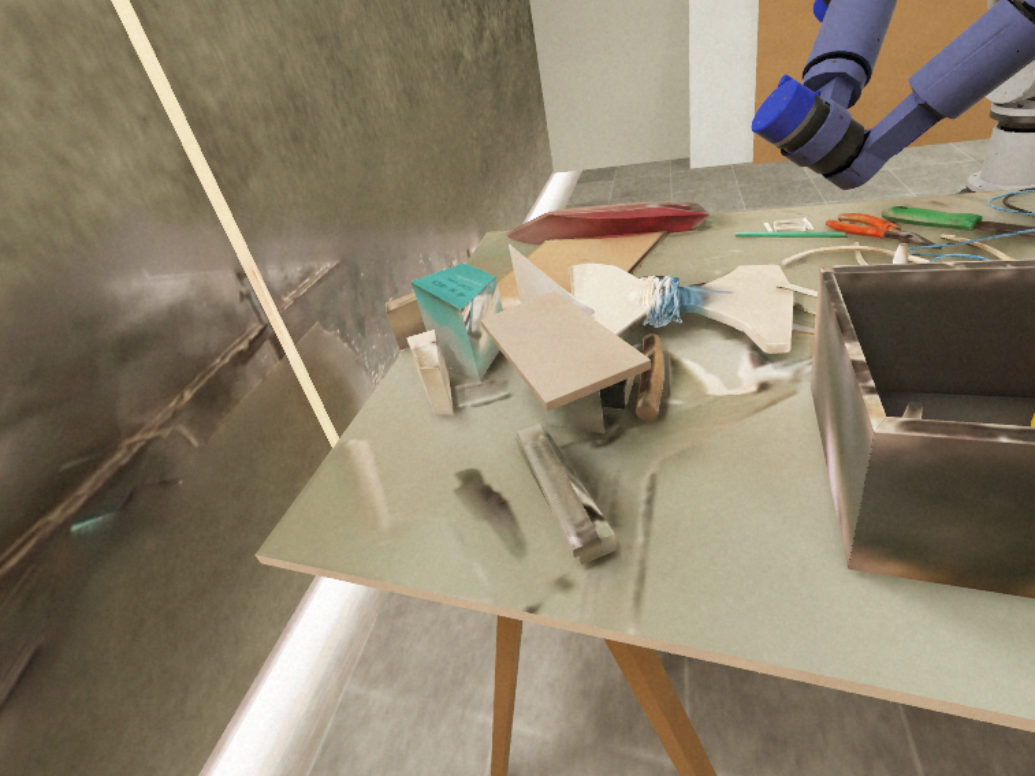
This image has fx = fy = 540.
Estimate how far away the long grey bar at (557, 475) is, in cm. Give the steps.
Real size ~ 13.9 cm
Opposite edges: (532, 426), (600, 557)
Size in pixels = sqrt((600 - 532)**2 + (557 - 426)**2) = 148 px
Depth = focal length * real size / size in pixels = 540 * 13.9 / 148 = 50.7 cm
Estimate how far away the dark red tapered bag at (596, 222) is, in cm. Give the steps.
Real size ~ 38.3 cm
Opposite edges: (511, 229), (709, 213)
Size in pixels = sqrt((709 - 511)**2 + (229 - 213)**2) = 199 px
Depth = focal length * real size / size in pixels = 540 * 38.3 / 199 = 103.9 cm
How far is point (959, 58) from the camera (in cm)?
53.1
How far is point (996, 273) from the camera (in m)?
0.46
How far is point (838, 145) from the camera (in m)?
0.61
